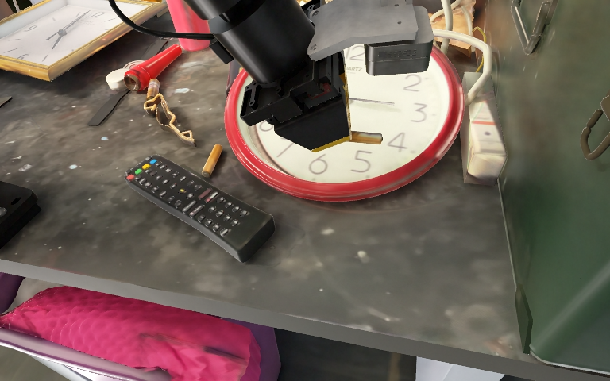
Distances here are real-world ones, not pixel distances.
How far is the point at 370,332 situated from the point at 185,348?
23.7cm

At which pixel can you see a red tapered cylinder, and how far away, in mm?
[148, 70], 556 mm

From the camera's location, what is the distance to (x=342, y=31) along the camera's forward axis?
241 mm

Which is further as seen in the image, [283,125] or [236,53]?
[283,125]

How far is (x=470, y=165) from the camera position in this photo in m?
0.38

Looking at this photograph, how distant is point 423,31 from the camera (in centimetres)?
24.0

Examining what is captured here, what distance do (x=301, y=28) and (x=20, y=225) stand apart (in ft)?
1.17

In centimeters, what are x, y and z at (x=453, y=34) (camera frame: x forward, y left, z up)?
(46.7, -18.1, 19.1)

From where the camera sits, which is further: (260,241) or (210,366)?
(210,366)

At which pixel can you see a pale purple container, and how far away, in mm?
(90, 364), 437 mm

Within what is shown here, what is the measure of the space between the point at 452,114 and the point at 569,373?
0.24m

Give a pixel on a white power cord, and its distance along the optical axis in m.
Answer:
(467, 38), 0.457 m

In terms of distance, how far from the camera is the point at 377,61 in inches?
9.67

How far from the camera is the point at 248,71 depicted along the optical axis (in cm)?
26.5

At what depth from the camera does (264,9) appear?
8.96 inches

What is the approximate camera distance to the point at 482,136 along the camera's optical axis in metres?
0.38

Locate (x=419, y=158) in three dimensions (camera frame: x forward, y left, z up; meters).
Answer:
(0.372, -0.112, 0.031)

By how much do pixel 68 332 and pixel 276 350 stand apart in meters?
0.58

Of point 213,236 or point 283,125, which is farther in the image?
point 213,236

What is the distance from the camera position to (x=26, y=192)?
1.287ft

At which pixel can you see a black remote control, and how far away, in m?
[206,212], 0.362 m
